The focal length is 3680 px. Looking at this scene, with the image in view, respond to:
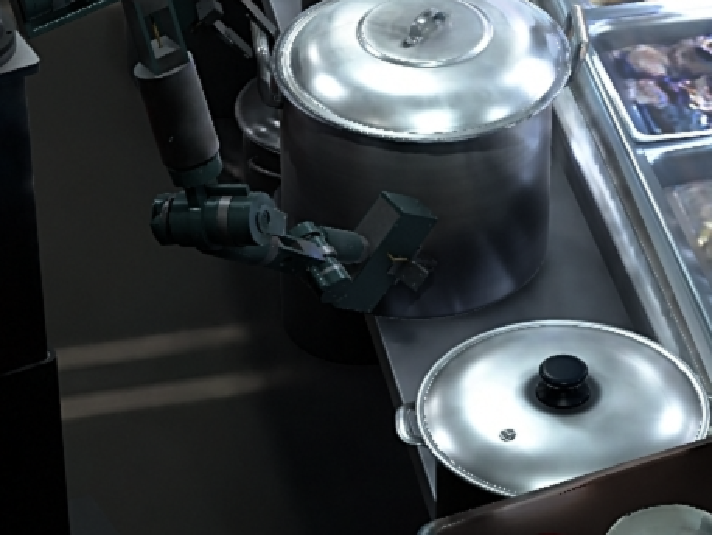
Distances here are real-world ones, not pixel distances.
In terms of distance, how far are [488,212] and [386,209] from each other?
0.202 m

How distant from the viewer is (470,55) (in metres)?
4.644

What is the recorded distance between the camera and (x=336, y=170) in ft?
15.263

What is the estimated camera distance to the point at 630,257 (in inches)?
187.95

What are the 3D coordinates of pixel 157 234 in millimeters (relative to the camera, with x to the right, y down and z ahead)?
(-222, -37, 4112)

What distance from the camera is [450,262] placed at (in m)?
4.704

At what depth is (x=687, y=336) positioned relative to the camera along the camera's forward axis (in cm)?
454.4

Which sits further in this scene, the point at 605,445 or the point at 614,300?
the point at 614,300

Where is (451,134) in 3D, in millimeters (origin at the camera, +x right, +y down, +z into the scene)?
(119, -165, 4577)

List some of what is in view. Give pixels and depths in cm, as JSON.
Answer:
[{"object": "large silver cookware", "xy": [498, 78], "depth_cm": 462.2}]

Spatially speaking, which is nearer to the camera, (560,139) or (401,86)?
(401,86)

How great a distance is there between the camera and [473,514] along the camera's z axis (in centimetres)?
410.5

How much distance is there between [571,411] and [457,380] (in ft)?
0.486

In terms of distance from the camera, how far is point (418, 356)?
15.420 ft

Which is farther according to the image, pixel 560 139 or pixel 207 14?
pixel 560 139

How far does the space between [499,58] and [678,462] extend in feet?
2.441

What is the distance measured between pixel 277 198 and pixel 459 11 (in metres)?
1.241

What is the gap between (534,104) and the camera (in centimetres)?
462.6
